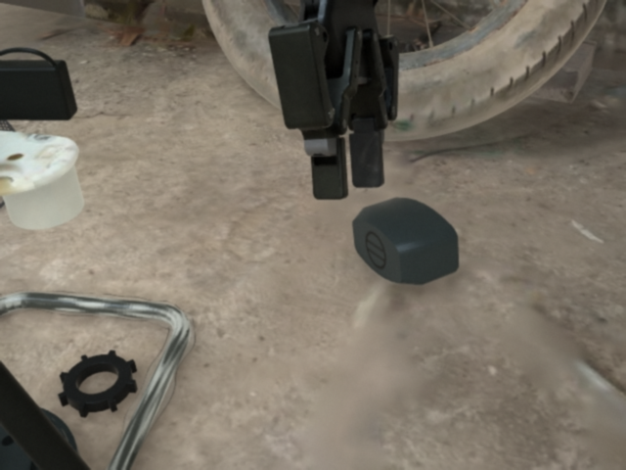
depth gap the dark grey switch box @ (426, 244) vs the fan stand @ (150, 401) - 70 mm
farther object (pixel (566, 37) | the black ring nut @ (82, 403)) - pixel (566, 37)
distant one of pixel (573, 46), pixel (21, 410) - pixel (573, 46)
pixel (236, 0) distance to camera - 770 mm
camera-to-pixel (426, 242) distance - 529 mm
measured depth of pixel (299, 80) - 399 mm
